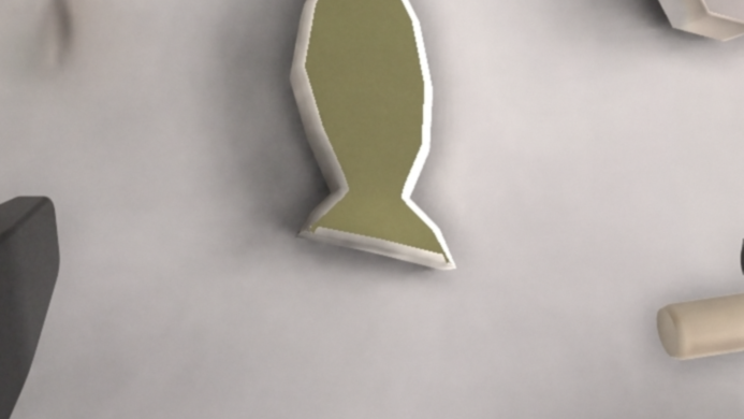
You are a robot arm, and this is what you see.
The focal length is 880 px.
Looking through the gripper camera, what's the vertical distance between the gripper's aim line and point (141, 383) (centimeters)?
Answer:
4.1 cm down
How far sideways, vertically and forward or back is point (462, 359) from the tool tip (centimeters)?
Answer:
1.4 cm right, 3.9 cm down, 2.8 cm forward
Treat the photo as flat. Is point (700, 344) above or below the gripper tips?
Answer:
below
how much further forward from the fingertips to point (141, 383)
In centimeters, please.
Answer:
2.5 cm
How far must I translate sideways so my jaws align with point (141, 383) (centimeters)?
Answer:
4.1 cm left
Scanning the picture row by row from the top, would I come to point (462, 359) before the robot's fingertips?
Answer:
no
